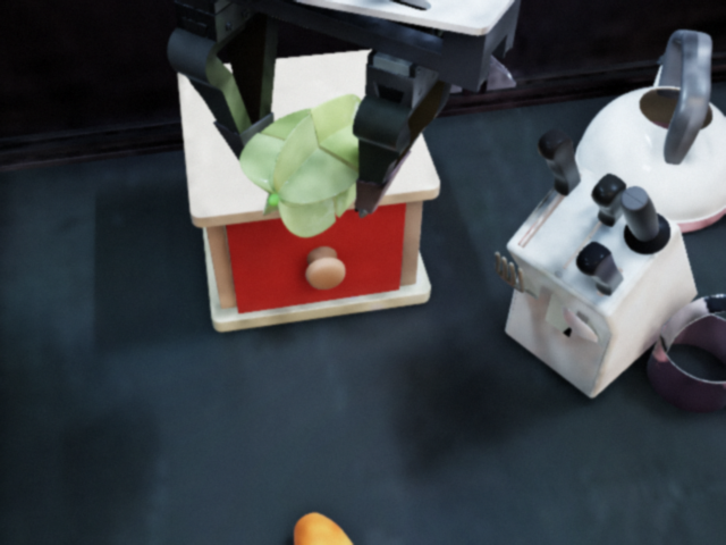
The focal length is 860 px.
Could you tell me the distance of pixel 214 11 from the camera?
33.1 cm

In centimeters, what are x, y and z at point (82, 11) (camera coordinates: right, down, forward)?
(-20.2, -18.7, 62.2)

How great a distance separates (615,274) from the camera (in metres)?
0.441

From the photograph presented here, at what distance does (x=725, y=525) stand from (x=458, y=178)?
318mm

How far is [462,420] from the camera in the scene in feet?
1.747

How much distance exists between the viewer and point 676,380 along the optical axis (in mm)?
527

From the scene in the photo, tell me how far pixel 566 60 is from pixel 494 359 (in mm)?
323

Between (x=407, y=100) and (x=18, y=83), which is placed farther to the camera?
(x=18, y=83)

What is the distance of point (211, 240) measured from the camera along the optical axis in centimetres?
52.4

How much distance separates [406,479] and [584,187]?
0.196 metres

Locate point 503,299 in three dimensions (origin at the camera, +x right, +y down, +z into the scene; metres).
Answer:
(0.097, 0.018, 0.599)

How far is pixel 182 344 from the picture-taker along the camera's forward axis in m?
0.568

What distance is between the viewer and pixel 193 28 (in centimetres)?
34.1

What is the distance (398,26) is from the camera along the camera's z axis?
1.010 ft

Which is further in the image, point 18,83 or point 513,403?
point 18,83

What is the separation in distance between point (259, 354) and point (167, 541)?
13.4cm

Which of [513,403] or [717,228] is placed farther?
[717,228]

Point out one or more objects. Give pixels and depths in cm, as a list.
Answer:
- purple container [712,395]: 52.4 cm
- toy sharpening steel [646,220]: 42.6 cm
- toy kitchen knife [610,193]: 42.1 cm
- toy paring knife [606,273]: 43.0 cm
- toy fork [515,284]: 49.6 cm
- green toy food [277,169]: 35.4 cm
